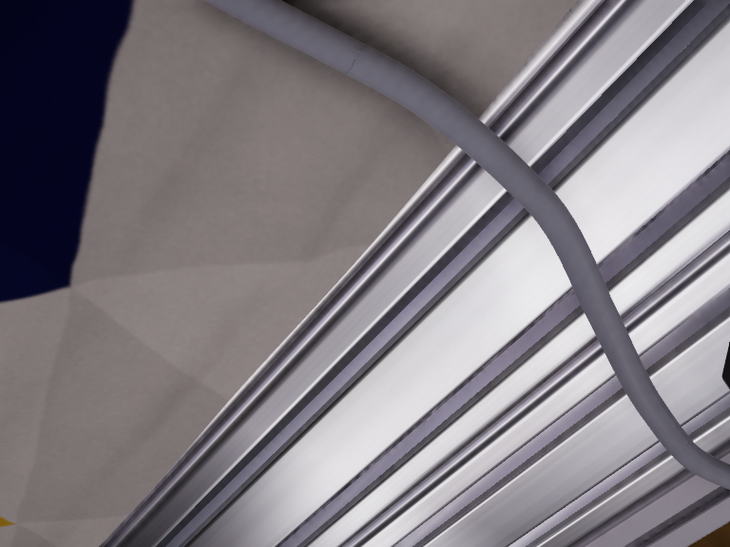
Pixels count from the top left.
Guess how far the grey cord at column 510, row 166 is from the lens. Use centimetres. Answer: 19
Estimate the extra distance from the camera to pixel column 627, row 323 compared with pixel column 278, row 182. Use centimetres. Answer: 4
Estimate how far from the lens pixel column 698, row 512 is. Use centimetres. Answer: 32
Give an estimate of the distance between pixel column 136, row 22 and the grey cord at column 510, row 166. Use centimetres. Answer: 9
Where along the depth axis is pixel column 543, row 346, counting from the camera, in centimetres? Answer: 26
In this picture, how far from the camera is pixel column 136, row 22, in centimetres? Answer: 18
